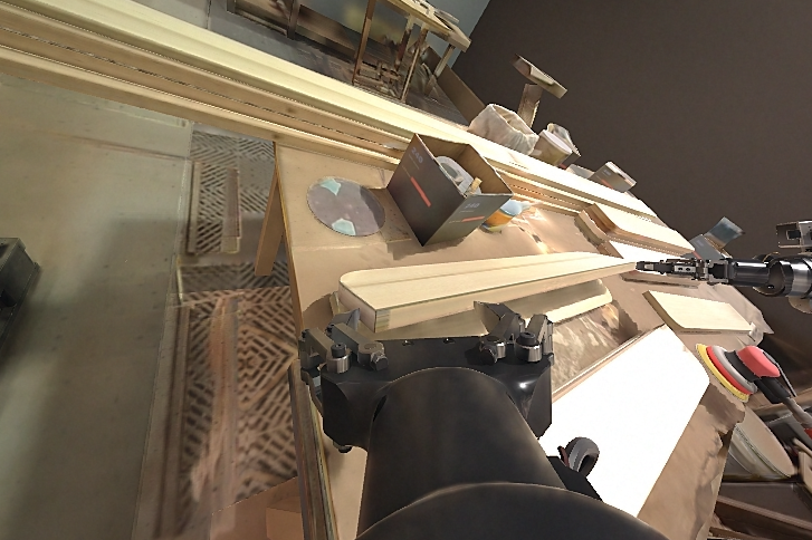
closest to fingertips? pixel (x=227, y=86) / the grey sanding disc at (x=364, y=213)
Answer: The grey sanding disc at (x=364, y=213).
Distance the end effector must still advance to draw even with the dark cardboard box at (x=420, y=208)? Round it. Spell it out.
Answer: Twenty centimetres.
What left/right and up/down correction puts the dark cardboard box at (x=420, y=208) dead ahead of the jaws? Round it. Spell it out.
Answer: Two centimetres right, then nine centimetres up.
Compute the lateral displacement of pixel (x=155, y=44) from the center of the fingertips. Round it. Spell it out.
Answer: Thirty-one centimetres left.
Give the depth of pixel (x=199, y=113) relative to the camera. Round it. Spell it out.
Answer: Thirty-seven centimetres.
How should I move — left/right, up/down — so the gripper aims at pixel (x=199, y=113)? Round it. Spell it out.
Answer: Twenty-eight centimetres left, then twenty-two centimetres up.
